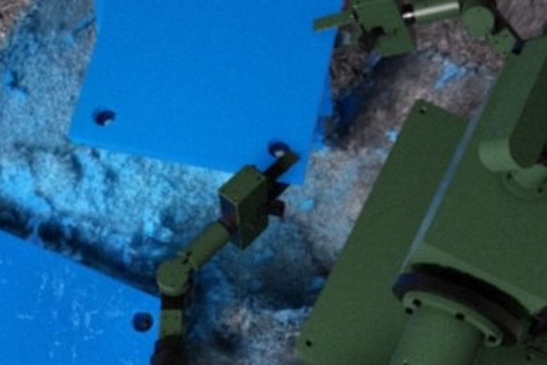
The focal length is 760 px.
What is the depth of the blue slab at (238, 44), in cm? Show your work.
Real size ~ 42.1 cm
Endpoints: (103, 14), (329, 64)
Size in the image = sqrt((329 - 103)**2 + (64 - 14)**2) = 231 px
Distance = focal length * real size / size in the image = 760 * 42.1 / 231 = 138.5 cm
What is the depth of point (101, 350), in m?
1.382
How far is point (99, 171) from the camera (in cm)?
154.2
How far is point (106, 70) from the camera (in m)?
1.355
